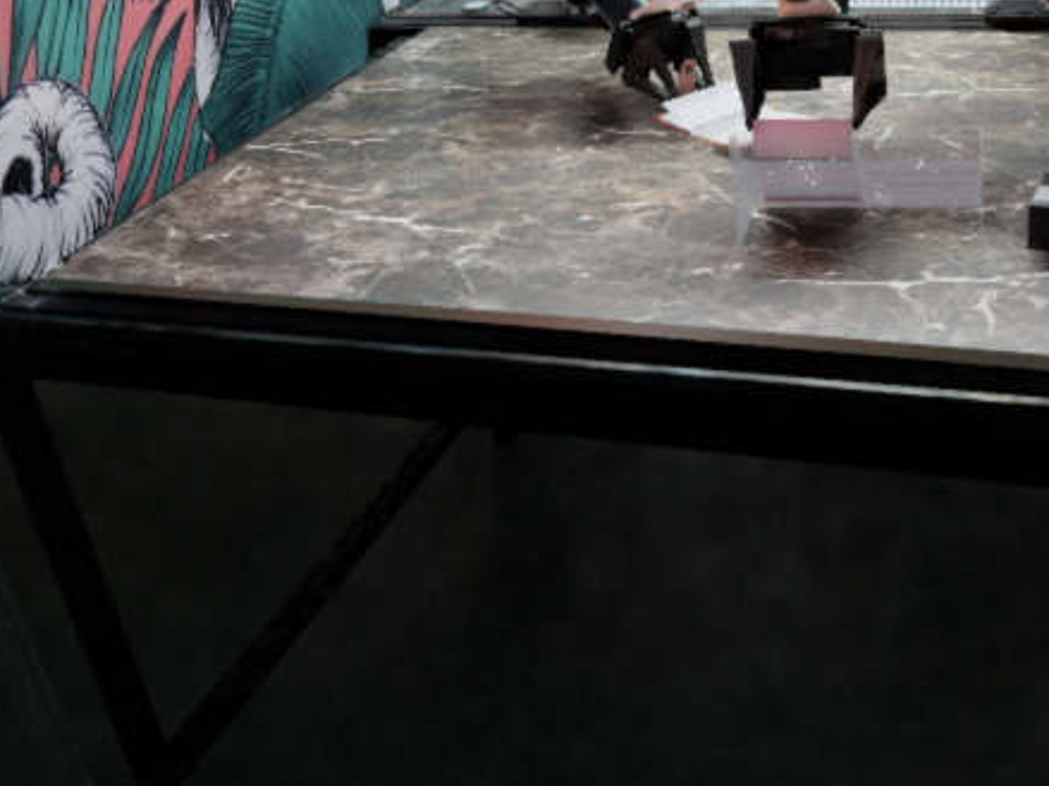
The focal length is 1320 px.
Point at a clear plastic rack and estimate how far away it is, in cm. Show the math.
Location: (861, 161)
Opposite edges: (733, 189), (981, 189)
Size in pixels = 981 - 733 = 248 px
True size: about 20.4 cm
Distance = focal length * true size / size in pixels = 1320 * 20.4 / 248 = 108.6 cm
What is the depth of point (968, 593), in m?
1.787
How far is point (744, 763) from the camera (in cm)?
156.4
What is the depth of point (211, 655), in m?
1.812
